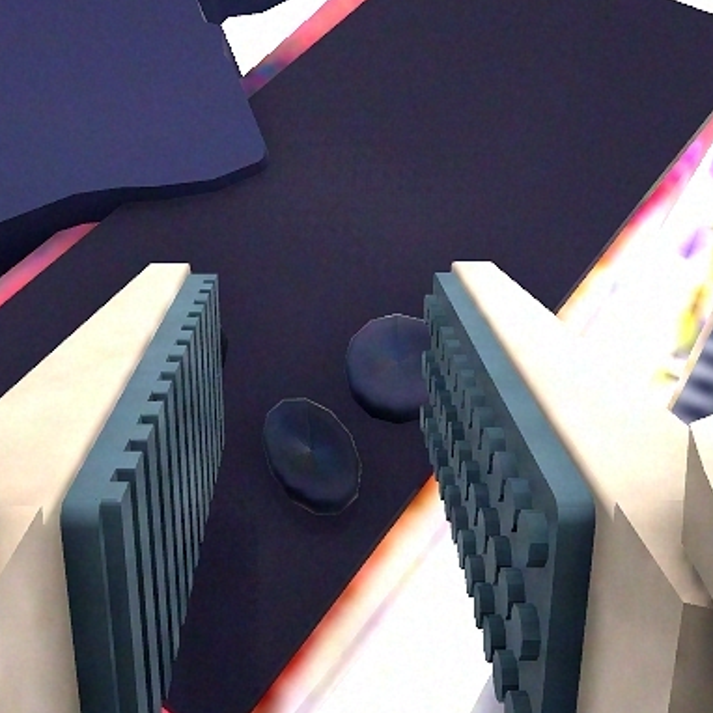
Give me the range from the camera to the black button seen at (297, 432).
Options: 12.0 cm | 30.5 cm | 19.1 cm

12.0 cm

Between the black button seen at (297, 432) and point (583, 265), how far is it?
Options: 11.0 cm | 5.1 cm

5.1 cm

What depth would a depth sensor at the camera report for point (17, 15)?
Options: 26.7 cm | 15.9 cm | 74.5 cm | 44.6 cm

15.9 cm

